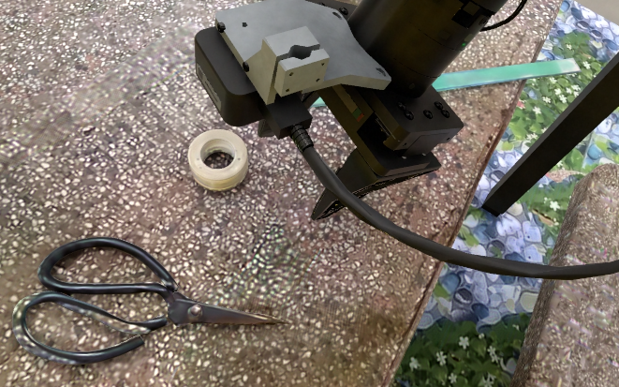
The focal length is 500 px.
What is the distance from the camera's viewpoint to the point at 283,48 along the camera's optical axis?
18.3 centimetres

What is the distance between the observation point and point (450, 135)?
27.1cm

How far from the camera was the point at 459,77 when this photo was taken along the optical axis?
0.425 meters

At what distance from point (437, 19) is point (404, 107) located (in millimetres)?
43

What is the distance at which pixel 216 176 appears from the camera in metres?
0.343

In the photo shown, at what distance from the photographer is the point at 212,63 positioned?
213 mm

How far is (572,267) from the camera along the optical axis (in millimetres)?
187

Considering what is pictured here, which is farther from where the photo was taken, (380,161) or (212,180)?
(212,180)

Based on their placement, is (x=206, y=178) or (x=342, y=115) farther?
(x=206, y=178)

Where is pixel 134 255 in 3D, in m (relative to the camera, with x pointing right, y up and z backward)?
(-0.114, -0.040, -0.327)

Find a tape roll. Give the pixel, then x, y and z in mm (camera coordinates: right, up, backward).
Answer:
(208,177), at (-69, 11, -342)

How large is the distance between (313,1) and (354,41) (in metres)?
0.046

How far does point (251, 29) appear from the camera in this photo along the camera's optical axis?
217 mm

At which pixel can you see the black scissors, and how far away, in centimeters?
(185,316), 31.4 centimeters

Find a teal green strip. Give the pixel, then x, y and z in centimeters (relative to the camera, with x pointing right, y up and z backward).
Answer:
(556,66), at (22.4, 11.5, -44.2)

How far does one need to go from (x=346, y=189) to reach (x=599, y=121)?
650mm

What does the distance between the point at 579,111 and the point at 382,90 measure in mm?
588

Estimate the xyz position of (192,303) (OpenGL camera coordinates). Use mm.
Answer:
(-74, -69, -318)

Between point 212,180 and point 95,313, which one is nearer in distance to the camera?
point 95,313

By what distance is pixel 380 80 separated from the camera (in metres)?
0.230
